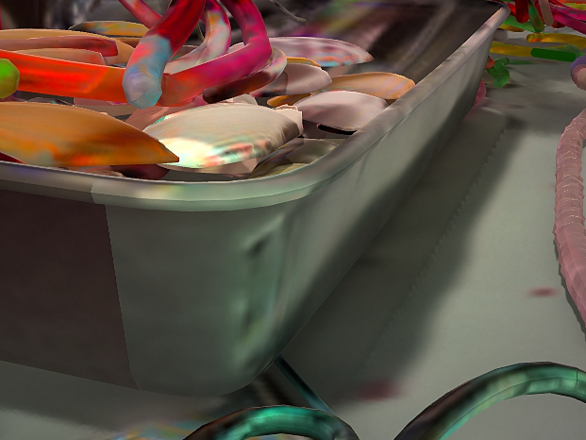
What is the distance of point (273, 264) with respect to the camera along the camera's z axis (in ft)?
0.494

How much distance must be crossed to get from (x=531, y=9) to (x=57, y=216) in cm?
31.8

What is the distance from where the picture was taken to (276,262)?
0.496ft

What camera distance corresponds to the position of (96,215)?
0.468ft

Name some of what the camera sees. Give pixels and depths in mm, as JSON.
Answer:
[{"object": "white shell", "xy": [191, 135], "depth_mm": 214}, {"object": "dark looped cord", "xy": [571, 379], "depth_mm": 134}, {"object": "orange shell", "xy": [107, 141], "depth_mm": 182}, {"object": "long pink strip", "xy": [577, 272], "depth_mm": 202}, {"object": "long curved tube", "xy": [175, 87], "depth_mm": 246}]

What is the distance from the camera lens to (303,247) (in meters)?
0.158

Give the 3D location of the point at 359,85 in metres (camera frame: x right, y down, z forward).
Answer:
(0.024, -0.048, 0.328)

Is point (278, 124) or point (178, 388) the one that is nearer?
point (178, 388)

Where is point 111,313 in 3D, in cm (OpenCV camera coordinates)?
(-3.0, 1.5, 15.2)

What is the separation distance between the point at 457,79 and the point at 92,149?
0.437 feet

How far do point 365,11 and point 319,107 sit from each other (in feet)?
0.319

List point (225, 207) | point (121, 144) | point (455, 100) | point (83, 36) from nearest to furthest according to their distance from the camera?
point (225, 207) → point (121, 144) → point (83, 36) → point (455, 100)

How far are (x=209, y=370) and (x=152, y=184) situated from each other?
0.037 m

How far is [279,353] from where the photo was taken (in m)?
0.170

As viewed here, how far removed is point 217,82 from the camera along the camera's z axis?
261mm

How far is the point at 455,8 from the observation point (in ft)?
1.177

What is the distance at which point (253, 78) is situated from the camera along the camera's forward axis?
10.56 inches

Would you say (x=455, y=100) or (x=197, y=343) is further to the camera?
(x=455, y=100)
